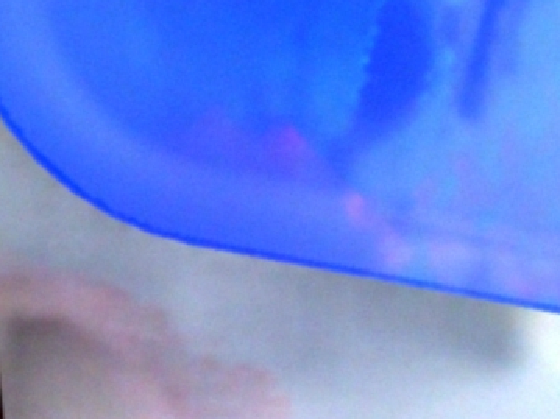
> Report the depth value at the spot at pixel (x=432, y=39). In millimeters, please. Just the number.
139
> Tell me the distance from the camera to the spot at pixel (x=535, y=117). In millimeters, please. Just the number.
143
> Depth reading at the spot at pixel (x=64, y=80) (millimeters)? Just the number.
134
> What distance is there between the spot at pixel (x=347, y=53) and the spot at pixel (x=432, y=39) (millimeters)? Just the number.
11
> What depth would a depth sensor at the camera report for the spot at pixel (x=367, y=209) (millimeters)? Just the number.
142
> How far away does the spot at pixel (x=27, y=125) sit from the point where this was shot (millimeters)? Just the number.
133
